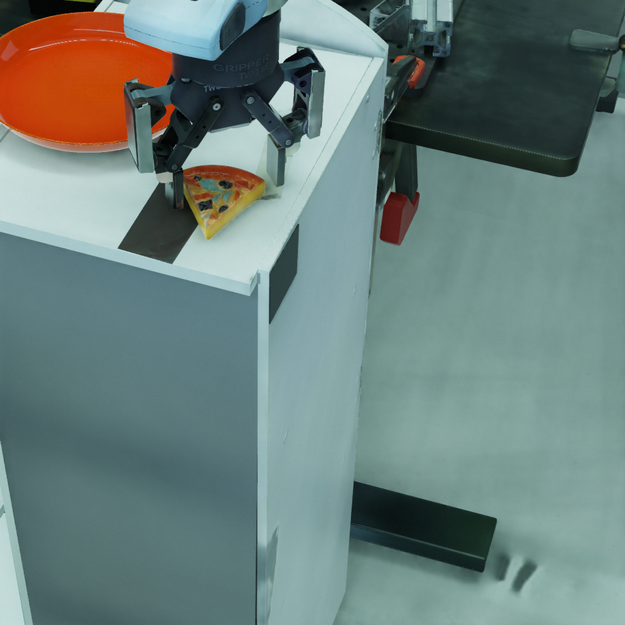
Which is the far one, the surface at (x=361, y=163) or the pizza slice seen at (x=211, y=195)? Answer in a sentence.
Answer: Measured from the camera, the farther of the surface at (x=361, y=163) and the pizza slice seen at (x=211, y=195) is the surface at (x=361, y=163).
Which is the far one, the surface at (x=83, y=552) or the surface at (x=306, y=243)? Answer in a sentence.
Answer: Measured from the camera, the farther of the surface at (x=83, y=552) and the surface at (x=306, y=243) is the surface at (x=83, y=552).
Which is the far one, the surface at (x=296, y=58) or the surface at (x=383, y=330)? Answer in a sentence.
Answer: Measured from the camera, the farther of the surface at (x=296, y=58) and the surface at (x=383, y=330) is the surface at (x=383, y=330).
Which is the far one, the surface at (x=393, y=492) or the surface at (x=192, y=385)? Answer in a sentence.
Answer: Measured from the camera, the farther of the surface at (x=393, y=492) and the surface at (x=192, y=385) is the surface at (x=393, y=492).
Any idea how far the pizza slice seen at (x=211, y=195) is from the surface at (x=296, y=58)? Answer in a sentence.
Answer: The surface at (x=296, y=58) lies at a distance from the pizza slice seen at (x=211, y=195) of about 0.4 ft.
